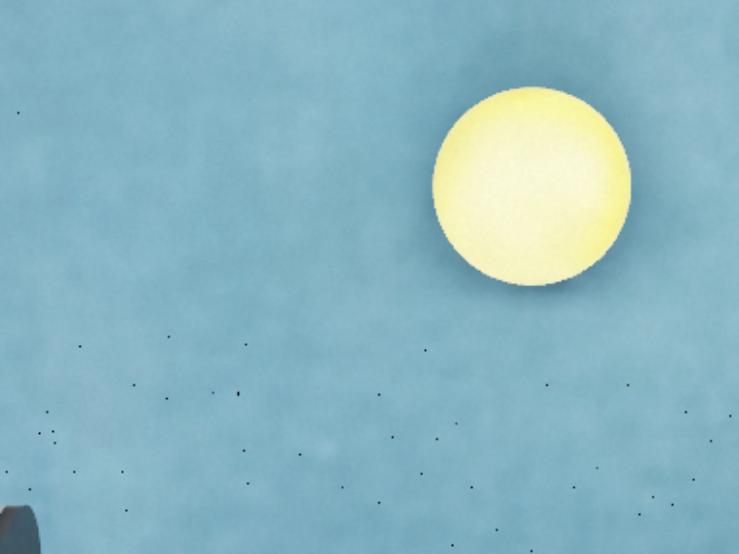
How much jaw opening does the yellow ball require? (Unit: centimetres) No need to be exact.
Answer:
approx. 5 centimetres
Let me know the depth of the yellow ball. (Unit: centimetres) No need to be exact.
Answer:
approx. 39 centimetres
